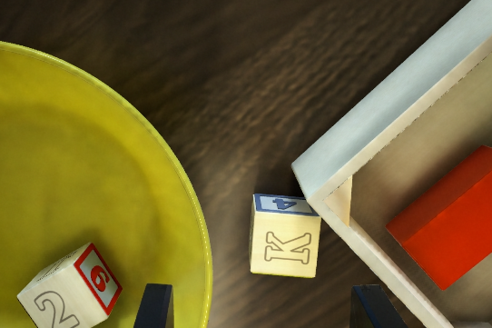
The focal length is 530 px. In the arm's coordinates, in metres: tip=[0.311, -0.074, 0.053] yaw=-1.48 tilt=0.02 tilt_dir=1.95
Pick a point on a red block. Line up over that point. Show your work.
Red block: at (472, 193)
Going straight down, the gripper lands at: (251, 192)
Gap right in the image ≈ 0.092 m
Gap up in the image ≈ 0.009 m
Image right, in the arm's axes = (cos(yaw), sin(yaw)) = (cos(-1.48), sin(-1.48)) = (0.091, -0.996)
Image up, in the arm's axes = (-sin(yaw), cos(yaw)) = (0.996, 0.091)
Move = gap right × image right + gap up × image up = 0.092 × (0.091, -0.996) + 0.009 × (0.996, 0.091) = (0.017, -0.091) m
Goal = tip + move = (0.311, -0.074) + (0.017, -0.091) = (0.328, -0.165) m
Distance to move = √(0.017² + (-0.091)²) = 0.093 m
Already lined up (within 0.02 m)? 0.093 ≥ 0.02, so no
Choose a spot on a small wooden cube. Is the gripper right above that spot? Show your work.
Small wooden cube: at (275, 243)
Going straight down, the gripper lands at: (251, 192)
Gap right in the image ≈ 0.011 m
Gap up in the image ≈ -0.016 m
Image right, in the arm's axes = (cos(yaw), sin(yaw)) = (cos(-1.48), sin(-1.48)) = (0.091, -0.996)
Image up, in the arm's axes = (-sin(yaw), cos(yaw)) = (0.996, 0.091)
Move = gap right × image right + gap up × image up = 0.011 × (0.091, -0.996) + (-0.016) × (0.996, 0.091) = (-0.015, -0.012) m
Goal = tip + move = (0.311, -0.074) + (-0.015, -0.012) = (0.296, -0.086) m
Distance to move = √((-0.015)² + (-0.012)²) = 0.019 m
Lined up (within 0.02 m)? 0.019 < 0.02, so yes
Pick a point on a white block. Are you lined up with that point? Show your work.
White block: at (56, 302)
Going straight down, the gripper lands at: (251, 192)
Gap right in the image ≈ -0.086 m
Gap up in the image ≈ -0.041 m
Image right, in the arm's axes = (cos(yaw), sin(yaw)) = (cos(-1.48), sin(-1.48)) = (0.091, -0.996)
Image up, in the arm's axes = (-sin(yaw), cos(yaw)) = (0.996, 0.091)
Move = gap right × image right + gap up × image up = -0.086 × (0.091, -0.996) + (-0.041) × (0.996, 0.091) = (-0.049, 0.082) m
Goal = tip + move = (0.311, -0.074) + (-0.049, 0.082) = (0.262, 0.008) m
Distance to move = √((-0.049)² + 0.082²) = 0.096 m
Lined up (within 0.02 m)? 0.096 ≥ 0.02, so no
